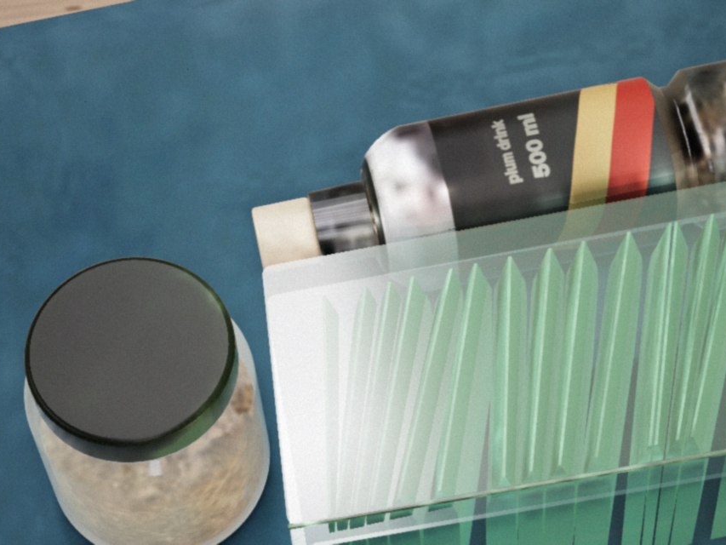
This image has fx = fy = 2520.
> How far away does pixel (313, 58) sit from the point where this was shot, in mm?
Around 980mm
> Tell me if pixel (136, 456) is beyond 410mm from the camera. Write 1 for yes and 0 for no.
1
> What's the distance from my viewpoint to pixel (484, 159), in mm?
Around 890mm
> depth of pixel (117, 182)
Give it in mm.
Around 957mm
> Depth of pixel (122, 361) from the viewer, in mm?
Around 816mm
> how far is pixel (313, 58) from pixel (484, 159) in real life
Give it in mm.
Around 118mm
